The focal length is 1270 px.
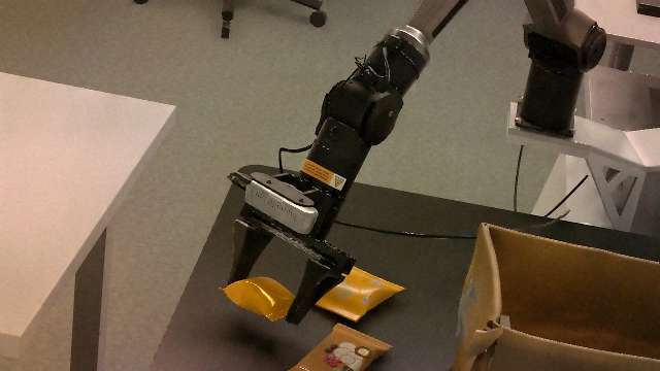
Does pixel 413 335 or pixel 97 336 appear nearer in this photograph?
pixel 413 335

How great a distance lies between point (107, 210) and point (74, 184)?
0.063 meters

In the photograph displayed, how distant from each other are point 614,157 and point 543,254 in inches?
21.61

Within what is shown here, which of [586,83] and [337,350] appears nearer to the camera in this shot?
[337,350]

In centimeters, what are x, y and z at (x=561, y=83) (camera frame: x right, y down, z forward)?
(30.6, -13.4, 167.1)

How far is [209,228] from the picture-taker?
9.599 feet

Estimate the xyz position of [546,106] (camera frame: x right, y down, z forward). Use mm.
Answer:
(288, -105, 1689)

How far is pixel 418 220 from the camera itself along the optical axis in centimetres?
164.2

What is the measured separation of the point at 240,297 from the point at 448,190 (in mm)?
1961

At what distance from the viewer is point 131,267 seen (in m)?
2.730

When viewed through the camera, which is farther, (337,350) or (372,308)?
(372,308)

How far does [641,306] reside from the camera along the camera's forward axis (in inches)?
49.73

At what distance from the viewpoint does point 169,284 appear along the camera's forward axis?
269.0 cm

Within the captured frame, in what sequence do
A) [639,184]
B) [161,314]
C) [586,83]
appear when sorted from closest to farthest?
1. [639,184]
2. [586,83]
3. [161,314]

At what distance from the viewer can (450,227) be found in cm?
163.7

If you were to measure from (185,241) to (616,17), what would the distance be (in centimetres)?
120.8

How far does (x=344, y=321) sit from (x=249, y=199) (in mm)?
202

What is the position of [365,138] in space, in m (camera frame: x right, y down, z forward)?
(0.038, -0.050, 1.340)

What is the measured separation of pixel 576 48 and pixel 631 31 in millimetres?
389

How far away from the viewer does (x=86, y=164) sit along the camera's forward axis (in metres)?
1.526

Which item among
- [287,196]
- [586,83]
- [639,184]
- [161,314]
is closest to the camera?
[287,196]

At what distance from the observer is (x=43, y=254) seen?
4.380 feet

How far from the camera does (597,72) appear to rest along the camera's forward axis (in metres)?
2.177
